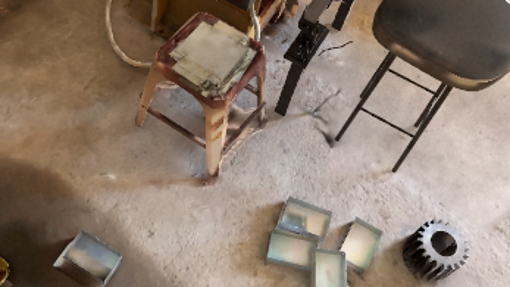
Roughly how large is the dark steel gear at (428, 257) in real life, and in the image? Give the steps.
True size ≈ 24.0 cm
Opposite edges: (413, 273), (456, 230)
Size in the image = √((456 - 413)² + (273 - 230)²) = 61 px
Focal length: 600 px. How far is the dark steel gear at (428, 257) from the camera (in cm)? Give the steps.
Depth = focal length × true size / size in the image = 600 × 24.0 / 61 = 236.1 cm
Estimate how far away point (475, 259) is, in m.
2.462
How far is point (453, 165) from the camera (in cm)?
269.1
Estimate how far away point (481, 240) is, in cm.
251.0
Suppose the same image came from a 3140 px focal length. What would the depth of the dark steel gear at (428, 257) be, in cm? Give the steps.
Depth = focal length × true size / size in the image = 3140 × 24.0 / 61 = 1235.4 cm
